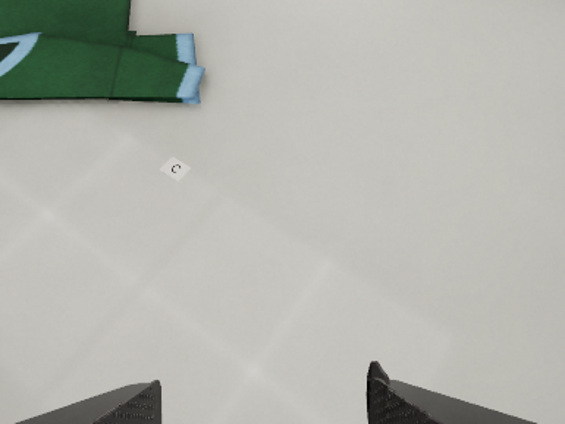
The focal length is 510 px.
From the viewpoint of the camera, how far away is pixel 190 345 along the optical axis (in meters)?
0.31

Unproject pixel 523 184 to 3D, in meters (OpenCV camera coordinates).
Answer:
(0.167, -0.021, 0.376)

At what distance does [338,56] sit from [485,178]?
0.16 m

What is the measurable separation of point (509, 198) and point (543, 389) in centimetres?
12.5

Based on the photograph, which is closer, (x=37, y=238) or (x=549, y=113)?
(x=37, y=238)

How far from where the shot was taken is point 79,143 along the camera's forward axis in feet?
1.25

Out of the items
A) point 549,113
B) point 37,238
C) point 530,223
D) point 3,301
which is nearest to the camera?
point 3,301

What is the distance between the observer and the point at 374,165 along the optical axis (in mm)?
379

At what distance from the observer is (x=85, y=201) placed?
1.161ft

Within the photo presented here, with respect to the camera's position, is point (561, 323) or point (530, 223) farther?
point (530, 223)

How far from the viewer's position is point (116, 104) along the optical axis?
15.75 inches

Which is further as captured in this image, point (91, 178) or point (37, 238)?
point (91, 178)

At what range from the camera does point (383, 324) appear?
0.32m

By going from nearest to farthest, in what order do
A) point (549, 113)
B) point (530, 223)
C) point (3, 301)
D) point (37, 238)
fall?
point (3, 301), point (37, 238), point (530, 223), point (549, 113)

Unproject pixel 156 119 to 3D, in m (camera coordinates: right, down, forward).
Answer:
(-0.101, -0.074, 0.394)

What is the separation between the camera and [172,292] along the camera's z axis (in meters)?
0.32

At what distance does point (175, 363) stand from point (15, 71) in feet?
0.92

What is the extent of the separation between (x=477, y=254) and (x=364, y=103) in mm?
143

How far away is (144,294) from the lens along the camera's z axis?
0.32 metres

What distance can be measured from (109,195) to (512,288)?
0.896 feet

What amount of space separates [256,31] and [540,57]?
24.1cm

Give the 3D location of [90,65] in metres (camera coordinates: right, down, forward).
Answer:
(-0.161, -0.123, 0.409)

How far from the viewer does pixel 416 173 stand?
377mm
